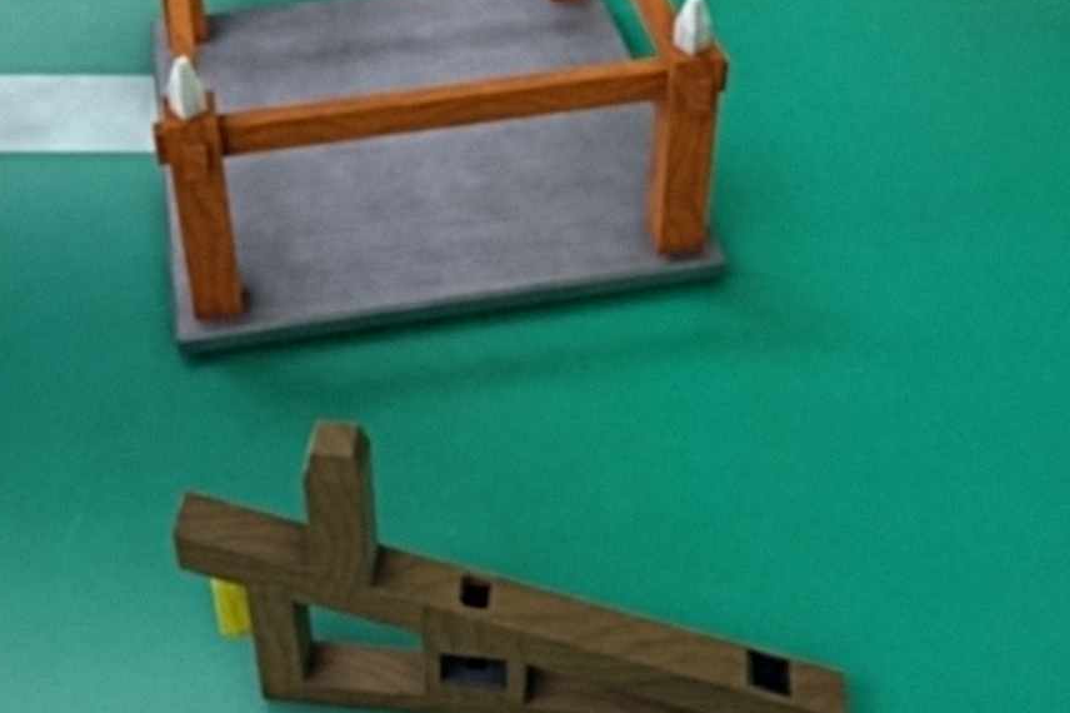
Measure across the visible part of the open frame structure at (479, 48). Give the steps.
Real size ≈ 16.9 cm
Opposite edges: (155, 85), (711, 23)
Size in pixels = √((711 − 155)² + (85 − 23)²) = 559 px
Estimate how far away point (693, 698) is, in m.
0.413
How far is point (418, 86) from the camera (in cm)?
63.4
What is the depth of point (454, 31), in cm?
66.3
